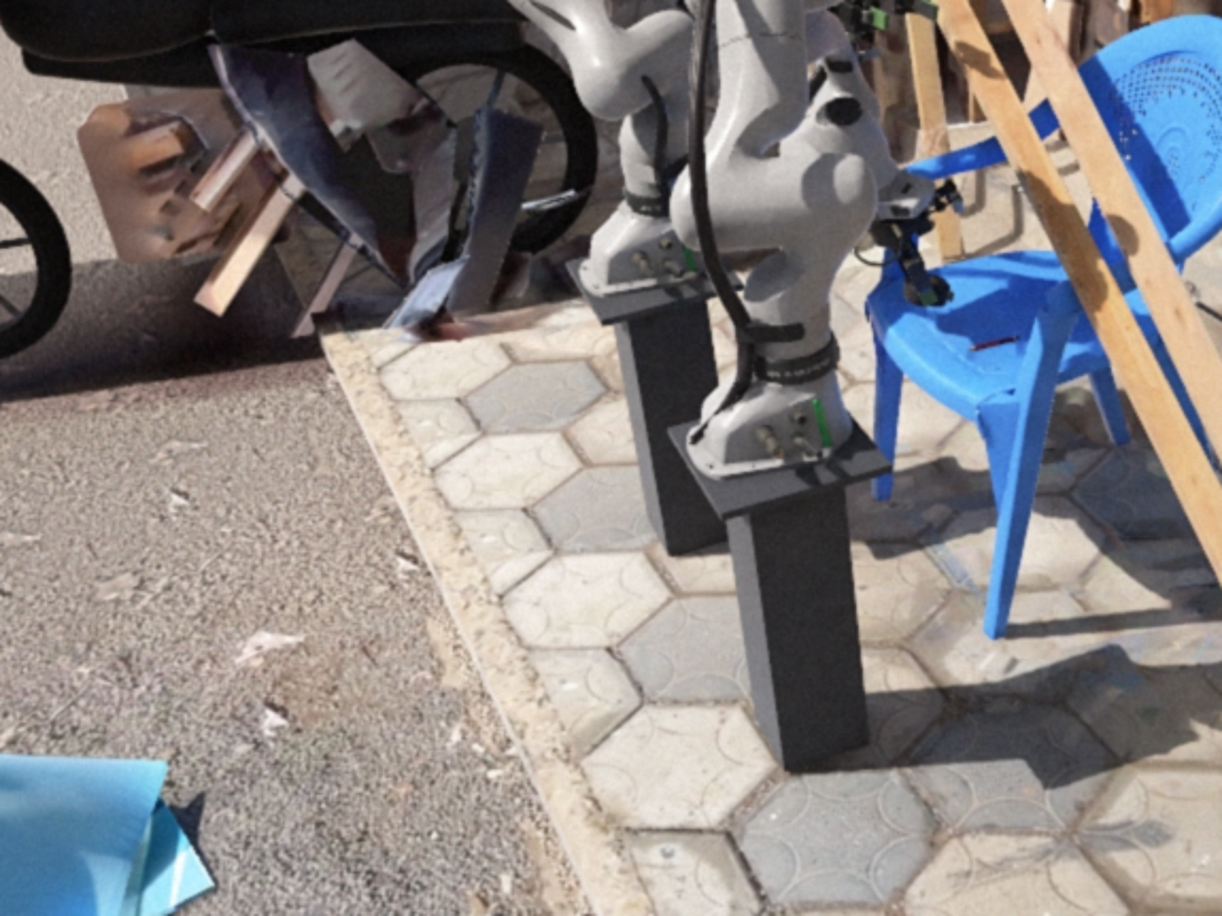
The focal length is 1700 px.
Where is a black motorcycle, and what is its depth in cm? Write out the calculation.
Location: (298, 113)
Edges: (82, 123), (597, 168)
Size in pixels = sqrt((597 - 82)^2 + (168 - 123)^2) = 517 px
Physical size ≈ 117.2 cm
Distance = focal length * physical size / size in pixels = 1700 * 117.2 / 517 = 385.4 cm
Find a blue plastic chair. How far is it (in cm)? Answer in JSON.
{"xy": [908, 334], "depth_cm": 268.3}
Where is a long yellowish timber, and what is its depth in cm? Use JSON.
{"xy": [923, 28], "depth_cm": 367.8}
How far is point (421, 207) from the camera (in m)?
3.871
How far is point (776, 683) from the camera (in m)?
2.406
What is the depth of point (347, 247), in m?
3.941
